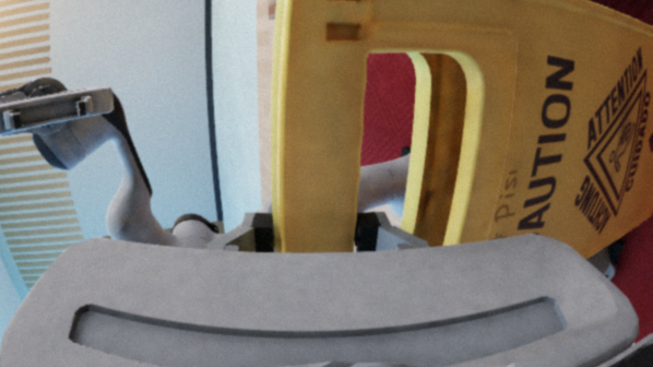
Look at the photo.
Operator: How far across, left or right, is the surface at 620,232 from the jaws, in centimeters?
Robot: Right by 40.7 centimeters.
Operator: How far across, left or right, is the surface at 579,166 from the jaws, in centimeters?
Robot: Right by 20.6 centimeters.
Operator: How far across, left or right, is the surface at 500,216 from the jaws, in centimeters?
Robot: Right by 11.7 centimeters.
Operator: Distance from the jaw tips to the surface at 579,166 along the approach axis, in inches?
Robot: About 1.1 inches.
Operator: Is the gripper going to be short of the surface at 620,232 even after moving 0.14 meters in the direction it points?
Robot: Nope.
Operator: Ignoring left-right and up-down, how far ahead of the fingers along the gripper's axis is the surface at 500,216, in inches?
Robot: About 0.3 inches.
